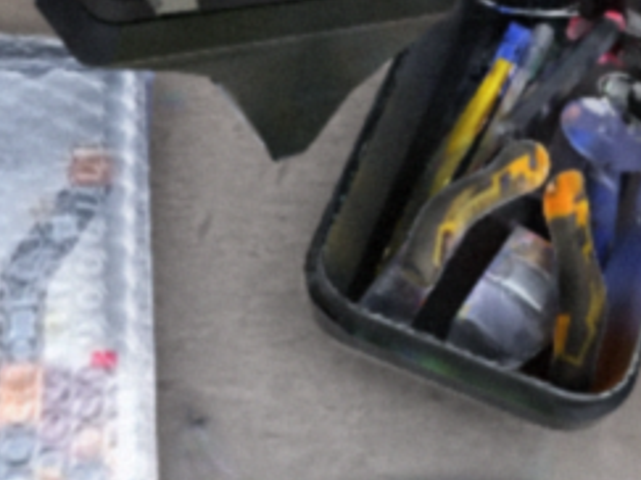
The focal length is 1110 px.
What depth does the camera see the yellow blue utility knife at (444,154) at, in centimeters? Roughly 42.3 centimeters.
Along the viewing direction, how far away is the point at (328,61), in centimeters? Maybe 26.8 centimeters.
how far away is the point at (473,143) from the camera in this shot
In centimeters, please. About 44.4 centimeters.
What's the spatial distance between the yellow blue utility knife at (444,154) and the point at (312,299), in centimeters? My estimate is 9.9 centimeters.
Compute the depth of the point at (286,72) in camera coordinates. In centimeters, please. I'd estimate 26.2 centimeters.
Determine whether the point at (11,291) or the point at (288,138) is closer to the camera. the point at (288,138)
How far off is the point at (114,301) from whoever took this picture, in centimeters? That's 36.7 centimeters.
